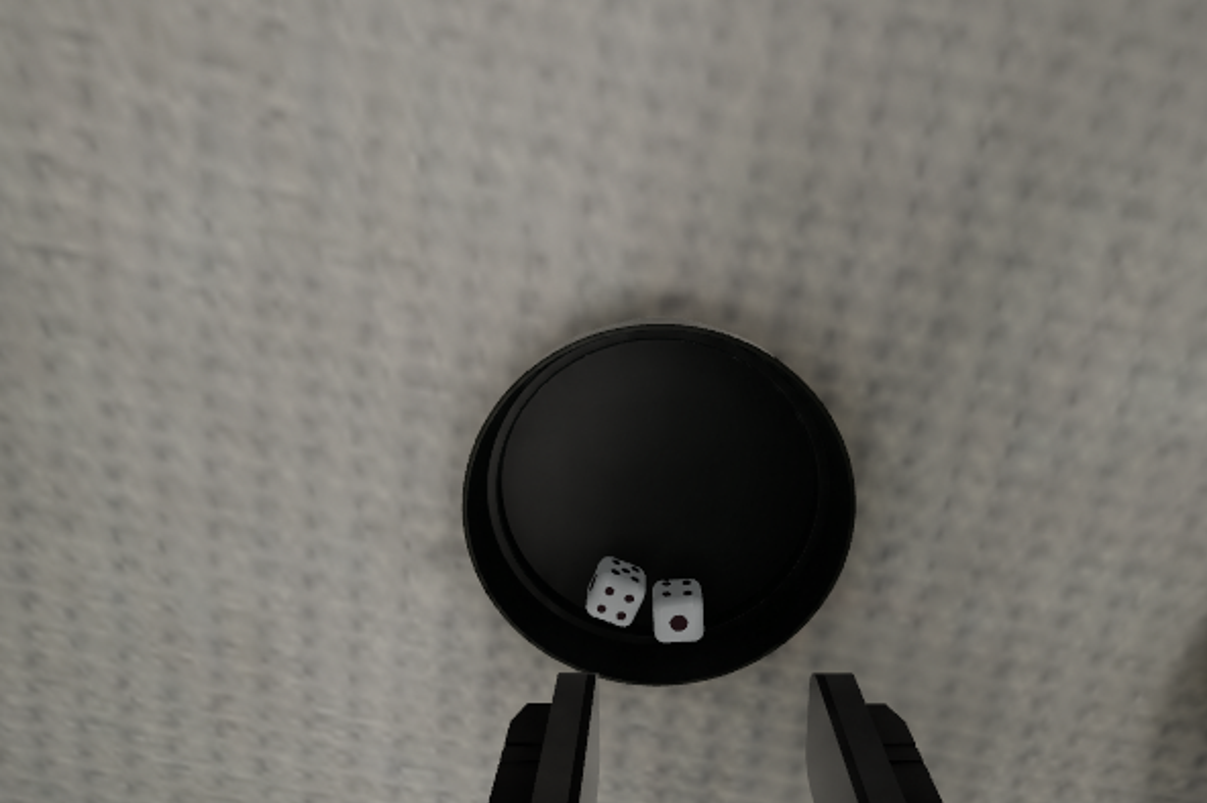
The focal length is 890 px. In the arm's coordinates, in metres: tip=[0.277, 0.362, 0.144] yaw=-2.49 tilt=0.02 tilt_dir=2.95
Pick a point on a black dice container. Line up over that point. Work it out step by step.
Black dice container: pixel (777, 502)
Where the gripper would land: (688, 575)
Error right in the image ≈ 0.020 m
Error up in the image ≈ 0.018 m
Image right, in the arm's axes = (cos(yaw), sin(yaw)) = (cos(-2.49), sin(-2.49)) = (-0.795, -0.606)
Image up, in the arm's axes = (-sin(yaw), cos(yaw)) = (0.606, -0.795)
Move = error right × image right + error up × image up = 0.020 × (-0.795, -0.606) + 0.018 × (0.606, -0.795) = (-0.005, -0.026) m
Goal = tip + move = (0.277, 0.362) + (-0.005, -0.026) = (0.272, 0.336) m
Length of the move = √((-0.005)² + (-0.026)²) = 0.026 m
Lined up before the move (within 0.02 m)? 0.026 ≥ 0.02, so no
